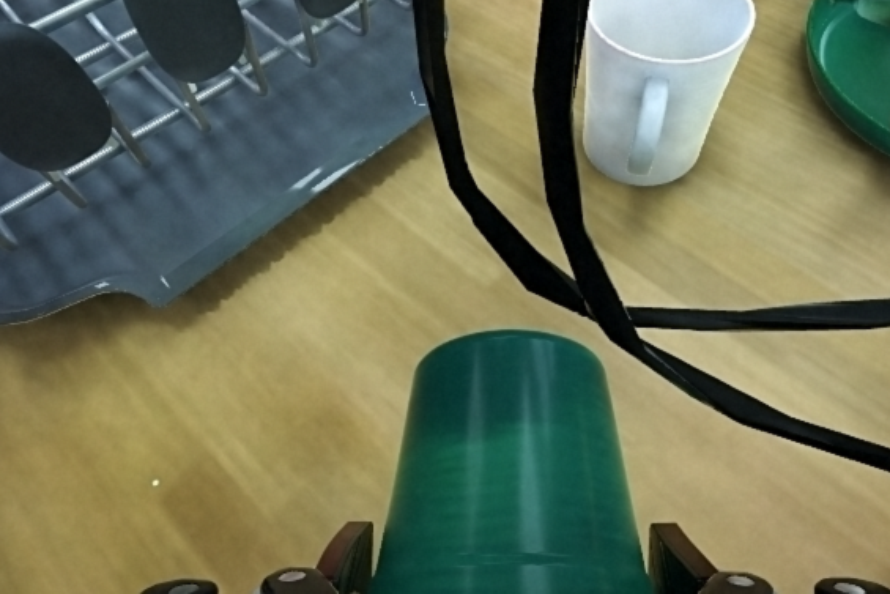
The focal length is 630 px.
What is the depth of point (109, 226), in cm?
29.9
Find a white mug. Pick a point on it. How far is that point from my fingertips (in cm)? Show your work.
Where the fingertips would meet: at (508, 552), depth ≈ 17.4 cm
White mug: at (654, 60), depth ≈ 25.7 cm
Ahead = object depth - fingertip depth = 25.7 - 17.4 = 8.3 cm
Right of the fingertips ≈ 6.1 cm
Down from the fingertips ≈ -16.6 cm
Distance = √(ahead² + right² + down²) = √(8.3² + 6.1² + (-16.6)²) = 19.5 cm
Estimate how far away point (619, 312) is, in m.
0.065
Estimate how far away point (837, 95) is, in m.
0.329
